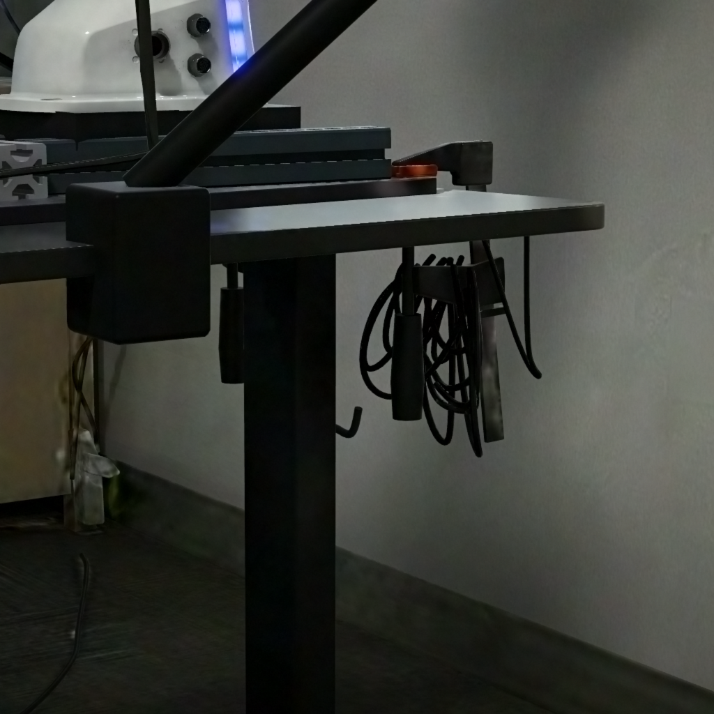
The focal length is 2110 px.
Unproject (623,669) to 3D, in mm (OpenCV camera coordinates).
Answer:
(321, 377, 2540)

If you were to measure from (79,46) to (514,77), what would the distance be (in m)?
1.11

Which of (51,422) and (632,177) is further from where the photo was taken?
(51,422)

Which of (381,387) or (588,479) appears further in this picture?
(381,387)

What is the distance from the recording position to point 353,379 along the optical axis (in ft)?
9.71

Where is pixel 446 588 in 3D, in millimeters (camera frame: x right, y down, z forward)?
(120, 310, 2827)

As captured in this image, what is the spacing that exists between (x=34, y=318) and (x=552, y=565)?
1.13 metres

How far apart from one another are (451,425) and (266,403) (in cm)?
15.6

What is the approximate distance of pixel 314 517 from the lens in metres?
1.77

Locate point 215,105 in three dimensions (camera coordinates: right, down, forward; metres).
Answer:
(-0.087, -0.155, 1.302)

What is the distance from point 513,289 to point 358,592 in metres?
0.58

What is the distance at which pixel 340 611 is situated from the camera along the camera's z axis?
303.2 centimetres

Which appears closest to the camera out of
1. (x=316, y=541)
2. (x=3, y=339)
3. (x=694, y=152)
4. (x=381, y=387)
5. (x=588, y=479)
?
(x=316, y=541)

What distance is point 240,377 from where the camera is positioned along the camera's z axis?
189.0cm

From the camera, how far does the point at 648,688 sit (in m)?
2.51

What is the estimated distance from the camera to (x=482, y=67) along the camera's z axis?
104.43 inches

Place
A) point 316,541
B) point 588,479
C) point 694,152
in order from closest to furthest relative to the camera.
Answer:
point 316,541
point 694,152
point 588,479

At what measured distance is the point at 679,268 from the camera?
2.39 m

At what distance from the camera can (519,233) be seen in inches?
59.72

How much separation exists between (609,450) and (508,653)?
1.158ft

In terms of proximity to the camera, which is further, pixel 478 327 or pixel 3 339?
pixel 3 339

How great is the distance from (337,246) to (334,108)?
1540 millimetres

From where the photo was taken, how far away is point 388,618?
2941 mm
